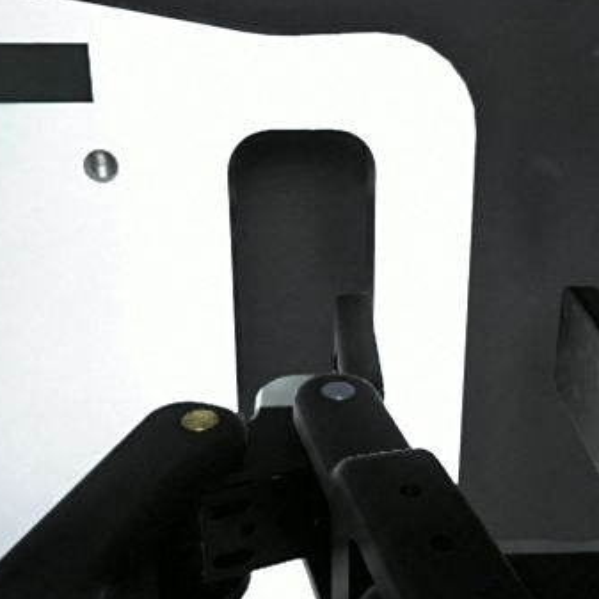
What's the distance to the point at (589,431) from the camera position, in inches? 6.0 inches
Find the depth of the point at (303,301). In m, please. 0.200 metres
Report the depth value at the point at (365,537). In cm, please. 9.4 centimetres
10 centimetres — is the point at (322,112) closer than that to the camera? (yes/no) No
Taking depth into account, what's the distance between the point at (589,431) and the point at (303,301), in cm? 7.1 centimetres
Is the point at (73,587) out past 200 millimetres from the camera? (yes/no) No
